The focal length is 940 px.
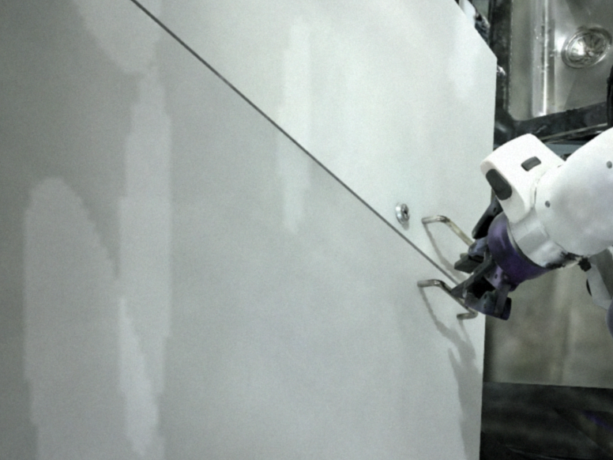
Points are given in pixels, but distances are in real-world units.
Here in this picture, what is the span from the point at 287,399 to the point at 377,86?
0.393m

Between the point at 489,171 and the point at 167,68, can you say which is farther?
the point at 489,171

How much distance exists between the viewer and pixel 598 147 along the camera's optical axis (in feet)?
2.465

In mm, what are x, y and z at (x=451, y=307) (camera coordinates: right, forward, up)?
(171, 1104, -92)

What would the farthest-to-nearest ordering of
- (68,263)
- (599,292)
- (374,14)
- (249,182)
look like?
(374,14)
(599,292)
(249,182)
(68,263)

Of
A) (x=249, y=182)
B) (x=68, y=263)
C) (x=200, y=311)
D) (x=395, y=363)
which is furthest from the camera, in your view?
(x=395, y=363)

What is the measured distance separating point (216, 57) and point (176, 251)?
0.183 metres

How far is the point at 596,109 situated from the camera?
1.776m

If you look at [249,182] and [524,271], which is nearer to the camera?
[249,182]

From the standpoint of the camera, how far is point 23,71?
2.048ft

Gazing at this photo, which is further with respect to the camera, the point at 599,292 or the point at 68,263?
the point at 599,292

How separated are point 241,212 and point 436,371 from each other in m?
0.365

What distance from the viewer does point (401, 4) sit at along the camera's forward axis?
1120 millimetres

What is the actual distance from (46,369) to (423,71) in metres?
0.681

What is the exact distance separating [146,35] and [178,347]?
0.789ft

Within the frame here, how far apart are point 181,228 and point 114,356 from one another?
122 mm

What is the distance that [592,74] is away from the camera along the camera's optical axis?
2.001 meters

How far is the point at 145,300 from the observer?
685 mm

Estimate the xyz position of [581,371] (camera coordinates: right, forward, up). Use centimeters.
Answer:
(32.4, 109.6, -16.7)

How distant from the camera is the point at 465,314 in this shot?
1.105m

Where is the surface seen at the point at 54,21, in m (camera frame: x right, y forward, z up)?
(-0.173, 0.654, 0.144)

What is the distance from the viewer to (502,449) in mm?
1586

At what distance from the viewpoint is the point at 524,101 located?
198.4cm
